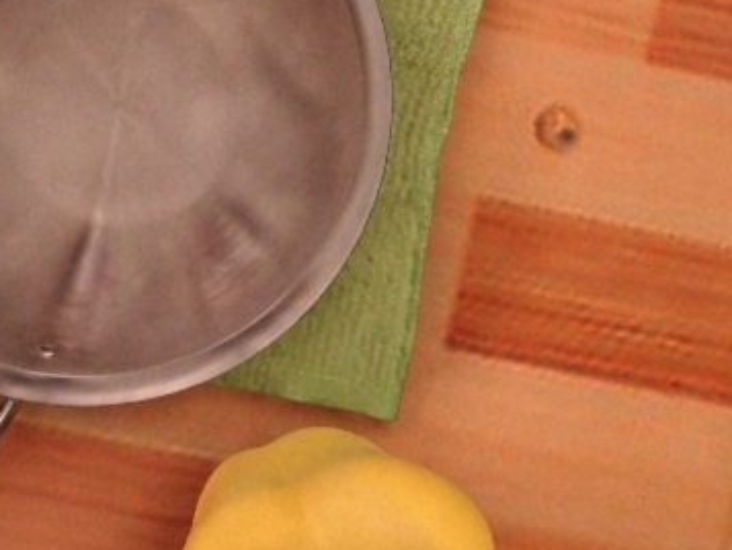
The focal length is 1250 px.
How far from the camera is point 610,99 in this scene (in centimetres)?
23.3

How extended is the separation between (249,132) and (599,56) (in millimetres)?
67

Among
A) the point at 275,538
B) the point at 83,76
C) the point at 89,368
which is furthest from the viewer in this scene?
the point at 83,76

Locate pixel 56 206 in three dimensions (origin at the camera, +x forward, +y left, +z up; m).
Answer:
(0.227, 0.056, 0.012)

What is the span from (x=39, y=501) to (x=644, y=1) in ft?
0.484

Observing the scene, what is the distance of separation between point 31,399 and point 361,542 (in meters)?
0.063

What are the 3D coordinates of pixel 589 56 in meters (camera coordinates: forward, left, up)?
(0.232, -0.042, 0.041)

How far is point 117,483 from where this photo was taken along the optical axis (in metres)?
0.238

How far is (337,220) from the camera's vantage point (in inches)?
7.81

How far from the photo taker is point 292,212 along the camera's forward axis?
0.217m

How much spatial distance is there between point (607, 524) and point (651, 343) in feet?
0.117

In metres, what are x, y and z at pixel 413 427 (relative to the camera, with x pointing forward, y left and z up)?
(0.237, -0.009, -0.029)

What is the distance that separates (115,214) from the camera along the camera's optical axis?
0.746ft

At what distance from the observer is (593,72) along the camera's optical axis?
232 millimetres

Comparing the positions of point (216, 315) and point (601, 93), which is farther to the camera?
point (601, 93)

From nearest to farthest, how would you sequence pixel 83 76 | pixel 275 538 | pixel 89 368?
pixel 275 538 < pixel 89 368 < pixel 83 76

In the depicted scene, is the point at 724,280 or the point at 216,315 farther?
the point at 724,280

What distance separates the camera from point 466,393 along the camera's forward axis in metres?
0.237

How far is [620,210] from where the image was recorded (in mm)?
235

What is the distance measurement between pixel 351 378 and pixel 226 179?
0.043 meters

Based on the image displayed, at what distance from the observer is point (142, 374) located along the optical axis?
0.655ft

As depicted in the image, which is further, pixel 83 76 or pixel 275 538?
pixel 83 76

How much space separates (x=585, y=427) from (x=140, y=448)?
8.4cm
